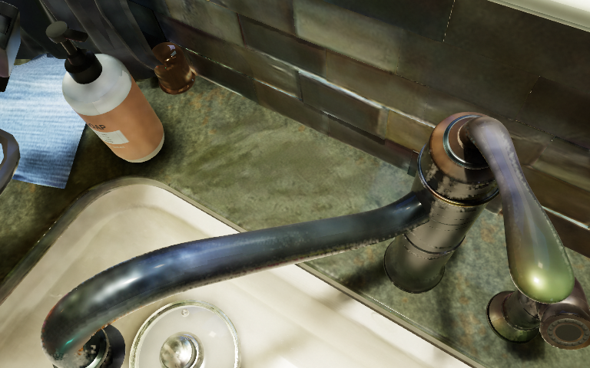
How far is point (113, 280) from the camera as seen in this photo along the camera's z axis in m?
0.190

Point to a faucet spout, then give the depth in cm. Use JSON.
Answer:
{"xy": [66, 340], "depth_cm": 19.3}

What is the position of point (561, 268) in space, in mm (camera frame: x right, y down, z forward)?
(89, 28, 152)

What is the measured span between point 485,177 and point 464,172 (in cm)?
1.1

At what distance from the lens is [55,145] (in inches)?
21.80

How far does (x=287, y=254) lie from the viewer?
0.235 meters

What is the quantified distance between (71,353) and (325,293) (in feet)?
1.008

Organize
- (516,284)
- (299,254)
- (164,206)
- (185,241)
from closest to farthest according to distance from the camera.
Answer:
(516,284)
(299,254)
(164,206)
(185,241)

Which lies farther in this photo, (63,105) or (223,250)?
(63,105)

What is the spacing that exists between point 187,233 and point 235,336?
0.174 metres

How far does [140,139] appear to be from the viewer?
49.6 centimetres

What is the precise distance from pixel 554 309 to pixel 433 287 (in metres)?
0.145

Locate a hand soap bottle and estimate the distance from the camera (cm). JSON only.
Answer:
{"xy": [114, 115], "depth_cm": 45.0}

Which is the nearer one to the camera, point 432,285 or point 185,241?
point 432,285

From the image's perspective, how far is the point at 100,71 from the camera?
1.415 feet

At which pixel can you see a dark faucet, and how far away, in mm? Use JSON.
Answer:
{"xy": [478, 140], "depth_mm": 207}

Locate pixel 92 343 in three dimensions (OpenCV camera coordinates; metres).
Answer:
(-0.096, 0.076, 0.216)

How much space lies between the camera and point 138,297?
0.191 m

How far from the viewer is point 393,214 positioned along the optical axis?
0.291 meters

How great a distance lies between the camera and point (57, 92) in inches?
22.94
